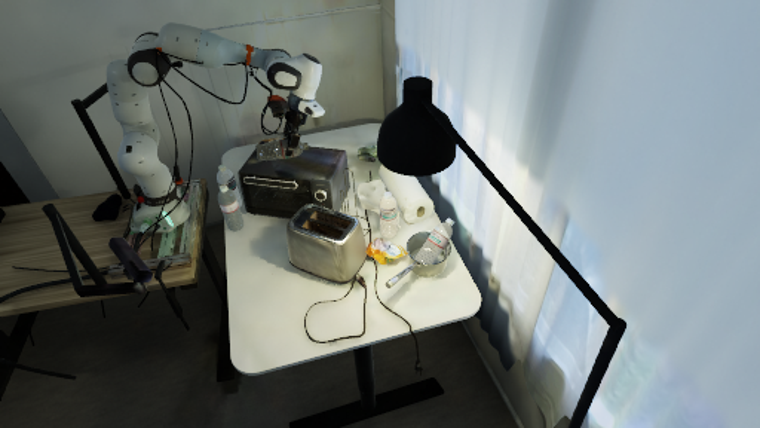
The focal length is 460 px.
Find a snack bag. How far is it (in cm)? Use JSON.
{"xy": [383, 253], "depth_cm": 157.7}
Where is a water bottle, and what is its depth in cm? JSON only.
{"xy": [438, 234], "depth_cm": 152.0}
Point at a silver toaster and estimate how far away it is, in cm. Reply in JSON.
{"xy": [321, 244], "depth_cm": 145.3}
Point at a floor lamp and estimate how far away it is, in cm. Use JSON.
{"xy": [404, 150], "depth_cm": 101.2}
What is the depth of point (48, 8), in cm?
191.4
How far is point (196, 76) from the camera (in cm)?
228.4
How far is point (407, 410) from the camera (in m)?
1.975
